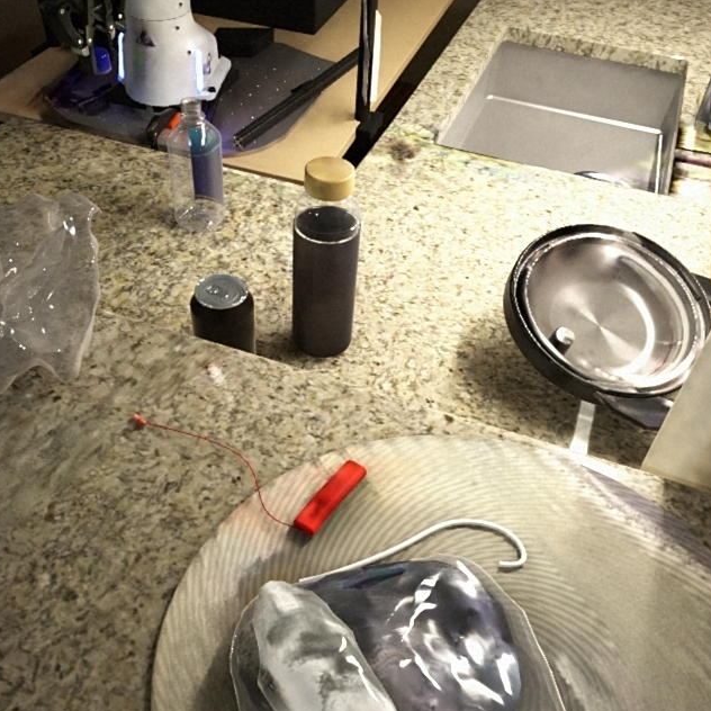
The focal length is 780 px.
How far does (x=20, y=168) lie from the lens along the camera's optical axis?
1.169 m

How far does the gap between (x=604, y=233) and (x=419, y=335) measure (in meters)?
0.247

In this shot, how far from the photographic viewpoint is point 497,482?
2.101ft

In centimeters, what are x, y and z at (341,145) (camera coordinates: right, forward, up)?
(-2.5, 137.7, 36.7)

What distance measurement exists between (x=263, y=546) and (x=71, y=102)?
1.114 meters

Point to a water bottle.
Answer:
[187, 137]

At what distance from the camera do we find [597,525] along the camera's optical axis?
61.6cm

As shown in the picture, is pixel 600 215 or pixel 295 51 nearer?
pixel 600 215

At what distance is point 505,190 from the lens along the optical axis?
120.6cm

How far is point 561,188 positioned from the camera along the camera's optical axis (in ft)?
4.005

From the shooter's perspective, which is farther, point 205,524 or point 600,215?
point 600,215

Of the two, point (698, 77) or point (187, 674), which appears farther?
point (698, 77)

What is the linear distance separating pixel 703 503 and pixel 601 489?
8.5 cm

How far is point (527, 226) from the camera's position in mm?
1138

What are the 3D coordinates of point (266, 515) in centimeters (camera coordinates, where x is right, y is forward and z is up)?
(-6.9, 60.1, -12.4)

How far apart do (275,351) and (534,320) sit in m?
0.299

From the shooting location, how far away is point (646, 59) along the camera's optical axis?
1.642 metres

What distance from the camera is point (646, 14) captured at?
1.788 meters
